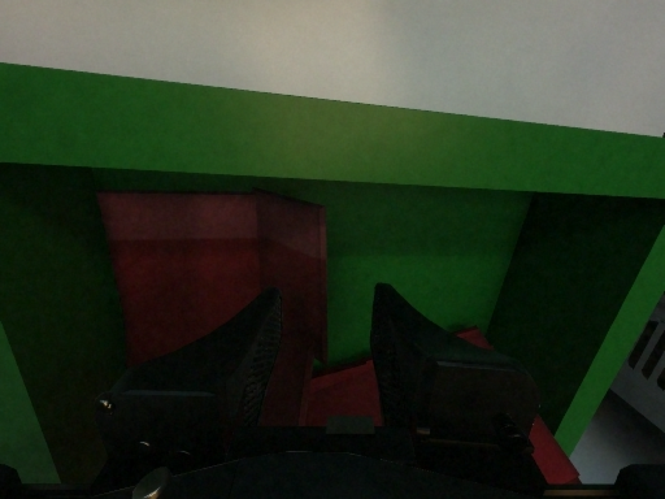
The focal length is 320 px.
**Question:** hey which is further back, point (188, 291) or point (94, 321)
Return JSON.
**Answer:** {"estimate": "point (188, 291)"}

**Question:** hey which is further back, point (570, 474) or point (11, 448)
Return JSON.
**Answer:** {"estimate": "point (570, 474)"}

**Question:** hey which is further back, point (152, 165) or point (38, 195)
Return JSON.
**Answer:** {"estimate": "point (38, 195)"}

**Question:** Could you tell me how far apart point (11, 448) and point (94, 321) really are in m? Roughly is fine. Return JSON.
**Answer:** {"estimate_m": 0.05}

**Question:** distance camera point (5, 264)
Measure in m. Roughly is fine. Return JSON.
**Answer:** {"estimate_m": 0.09}

